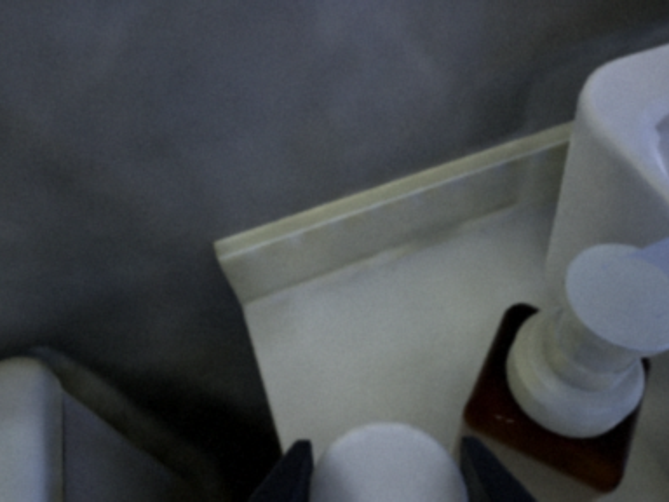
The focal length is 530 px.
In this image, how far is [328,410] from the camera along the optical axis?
0.994 ft

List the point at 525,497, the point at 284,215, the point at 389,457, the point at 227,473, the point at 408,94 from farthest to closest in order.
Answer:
the point at 227,473 > the point at 284,215 > the point at 408,94 > the point at 389,457 > the point at 525,497

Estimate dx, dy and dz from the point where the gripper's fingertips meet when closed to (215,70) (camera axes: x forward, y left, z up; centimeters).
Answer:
(10.6, 5.8, 11.4)

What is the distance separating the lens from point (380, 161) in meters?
0.288

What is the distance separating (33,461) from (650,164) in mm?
317

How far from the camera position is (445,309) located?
1.082 ft

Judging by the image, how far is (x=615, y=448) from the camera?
18.1 cm

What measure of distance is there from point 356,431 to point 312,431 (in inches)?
8.05

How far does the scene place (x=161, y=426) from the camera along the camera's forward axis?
1.530ft

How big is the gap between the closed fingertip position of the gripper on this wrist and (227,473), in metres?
0.597

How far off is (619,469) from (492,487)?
5.09 inches

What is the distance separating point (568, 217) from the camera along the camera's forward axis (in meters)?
0.269

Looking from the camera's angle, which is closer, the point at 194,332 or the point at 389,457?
the point at 389,457

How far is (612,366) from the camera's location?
0.154m

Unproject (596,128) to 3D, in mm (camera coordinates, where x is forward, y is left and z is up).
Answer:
(218, -108, 51)

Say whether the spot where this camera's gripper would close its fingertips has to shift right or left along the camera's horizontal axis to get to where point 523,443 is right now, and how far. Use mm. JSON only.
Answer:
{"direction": "right", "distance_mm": 57}

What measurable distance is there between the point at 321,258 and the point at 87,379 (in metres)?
0.186

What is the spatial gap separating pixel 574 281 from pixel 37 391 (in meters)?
0.285

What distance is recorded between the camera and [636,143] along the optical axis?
8.20 inches

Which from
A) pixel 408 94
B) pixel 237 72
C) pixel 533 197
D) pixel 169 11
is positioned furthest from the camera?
pixel 533 197

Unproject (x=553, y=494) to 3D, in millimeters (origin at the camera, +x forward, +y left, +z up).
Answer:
(210, -87, -96)

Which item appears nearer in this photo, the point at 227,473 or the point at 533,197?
the point at 533,197

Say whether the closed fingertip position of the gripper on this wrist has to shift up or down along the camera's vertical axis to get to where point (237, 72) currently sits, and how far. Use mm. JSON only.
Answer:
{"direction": "up", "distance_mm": 114}

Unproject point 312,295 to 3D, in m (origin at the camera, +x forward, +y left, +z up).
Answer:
(0.345, 0.014, -0.029)

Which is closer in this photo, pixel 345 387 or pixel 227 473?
pixel 345 387

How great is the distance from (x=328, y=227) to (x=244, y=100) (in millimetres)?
93

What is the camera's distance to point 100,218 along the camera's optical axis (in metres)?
0.253
